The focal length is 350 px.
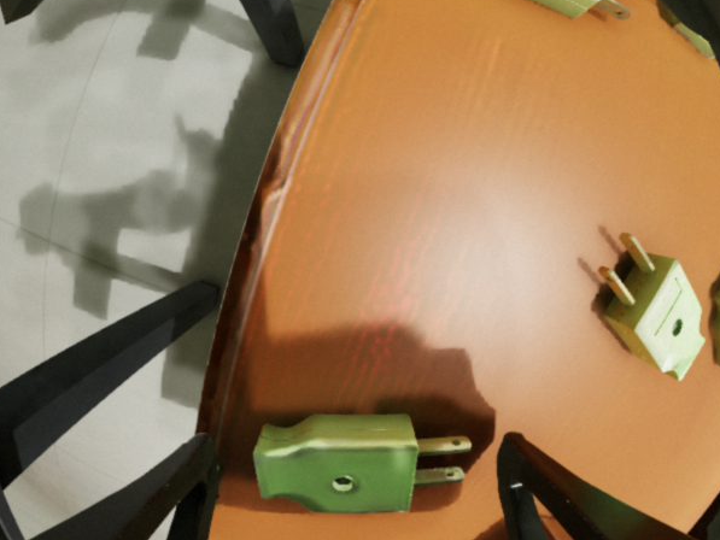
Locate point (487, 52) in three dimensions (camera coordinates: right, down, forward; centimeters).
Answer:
(3.6, -6.1, 8.0)

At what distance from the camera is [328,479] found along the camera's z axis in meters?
0.082

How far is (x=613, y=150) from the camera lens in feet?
0.278

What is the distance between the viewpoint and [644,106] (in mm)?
82

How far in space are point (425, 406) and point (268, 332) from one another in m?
0.050

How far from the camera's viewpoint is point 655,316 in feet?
0.254

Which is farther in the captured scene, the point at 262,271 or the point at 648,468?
the point at 648,468

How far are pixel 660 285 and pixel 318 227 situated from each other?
0.101 m

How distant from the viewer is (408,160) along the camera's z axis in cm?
8.5

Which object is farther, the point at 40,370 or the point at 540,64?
the point at 40,370

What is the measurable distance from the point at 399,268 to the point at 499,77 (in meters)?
0.060

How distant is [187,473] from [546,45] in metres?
0.154

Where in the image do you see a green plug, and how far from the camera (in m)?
[309, 475], 0.082 m

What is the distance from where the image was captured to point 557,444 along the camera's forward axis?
102 millimetres

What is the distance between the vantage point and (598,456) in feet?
0.345

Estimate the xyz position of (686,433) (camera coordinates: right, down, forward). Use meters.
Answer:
(0.169, 0.084, 0.108)

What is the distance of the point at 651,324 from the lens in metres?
0.078
